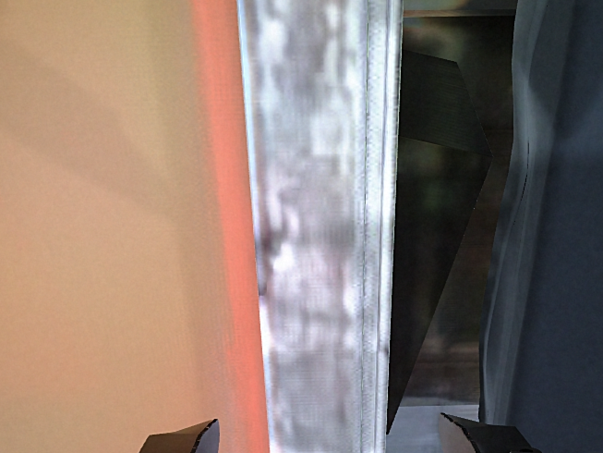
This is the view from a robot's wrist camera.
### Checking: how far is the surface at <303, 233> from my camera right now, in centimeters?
24 centimeters

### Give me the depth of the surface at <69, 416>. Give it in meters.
0.32 meters

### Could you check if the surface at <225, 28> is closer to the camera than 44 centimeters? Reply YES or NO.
YES

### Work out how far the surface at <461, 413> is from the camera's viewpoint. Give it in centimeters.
165 centimeters

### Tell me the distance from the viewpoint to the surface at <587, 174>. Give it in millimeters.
257 millimeters

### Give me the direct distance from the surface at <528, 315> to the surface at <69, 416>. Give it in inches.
7 inches

